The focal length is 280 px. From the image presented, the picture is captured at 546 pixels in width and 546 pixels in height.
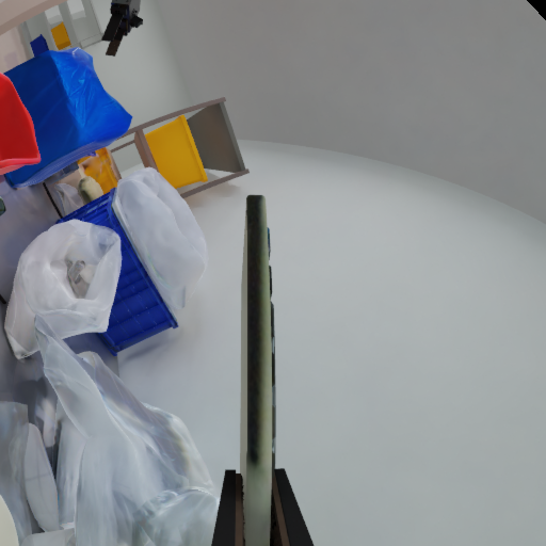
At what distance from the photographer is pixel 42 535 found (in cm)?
14.6

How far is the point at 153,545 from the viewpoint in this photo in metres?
0.323

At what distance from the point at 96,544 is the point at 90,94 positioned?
970 mm

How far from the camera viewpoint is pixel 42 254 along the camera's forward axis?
38.5 cm

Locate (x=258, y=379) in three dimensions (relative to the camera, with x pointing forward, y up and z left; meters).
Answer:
(0.090, -0.035, 0.004)

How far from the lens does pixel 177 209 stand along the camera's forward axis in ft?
3.358

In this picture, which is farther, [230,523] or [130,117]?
[130,117]

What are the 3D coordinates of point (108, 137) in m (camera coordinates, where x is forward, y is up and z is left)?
(0.686, 0.422, 0.477)

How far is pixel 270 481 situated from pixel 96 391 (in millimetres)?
278

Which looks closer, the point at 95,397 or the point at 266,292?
the point at 266,292

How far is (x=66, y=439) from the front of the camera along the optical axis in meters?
0.325

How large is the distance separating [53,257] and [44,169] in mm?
384

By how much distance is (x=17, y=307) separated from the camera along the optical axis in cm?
34.3

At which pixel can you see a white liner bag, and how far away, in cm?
[158,204], 72.3 cm

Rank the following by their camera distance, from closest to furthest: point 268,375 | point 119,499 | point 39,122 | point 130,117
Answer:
1. point 268,375
2. point 119,499
3. point 39,122
4. point 130,117

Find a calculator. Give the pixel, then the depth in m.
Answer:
(261, 445), 0.081 m

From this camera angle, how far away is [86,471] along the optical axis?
8.93 inches

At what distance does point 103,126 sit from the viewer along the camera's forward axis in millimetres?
653

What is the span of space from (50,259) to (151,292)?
0.415 metres
